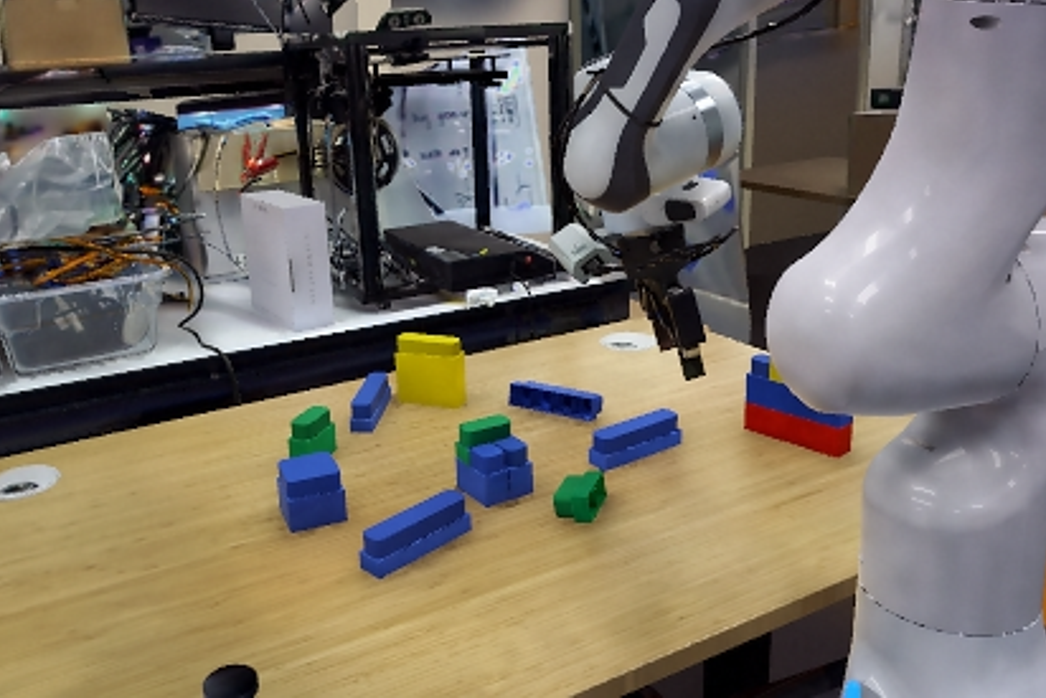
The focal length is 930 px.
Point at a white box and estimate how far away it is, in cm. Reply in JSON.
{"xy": [272, 255], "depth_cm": 157.8}
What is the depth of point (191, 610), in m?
0.869
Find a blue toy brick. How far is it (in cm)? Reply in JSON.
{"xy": [483, 470], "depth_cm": 102.6}
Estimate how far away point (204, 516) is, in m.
1.043
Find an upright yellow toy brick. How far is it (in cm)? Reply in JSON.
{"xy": [430, 366], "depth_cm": 130.7}
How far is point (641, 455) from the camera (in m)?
1.128
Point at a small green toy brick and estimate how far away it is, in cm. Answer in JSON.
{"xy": [585, 508], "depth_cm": 98.0}
